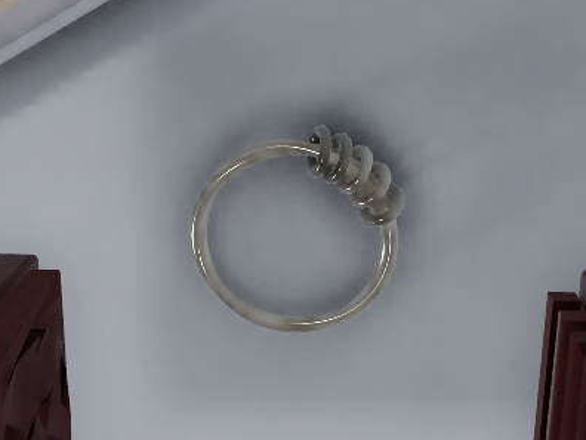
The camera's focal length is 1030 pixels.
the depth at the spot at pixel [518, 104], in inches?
4.4 in.
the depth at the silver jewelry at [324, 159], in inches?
4.2 in.
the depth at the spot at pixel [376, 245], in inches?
4.6 in.
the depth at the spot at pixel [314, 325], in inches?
4.6 in.
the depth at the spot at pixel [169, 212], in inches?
4.6 in.
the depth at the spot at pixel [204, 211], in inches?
4.5 in.
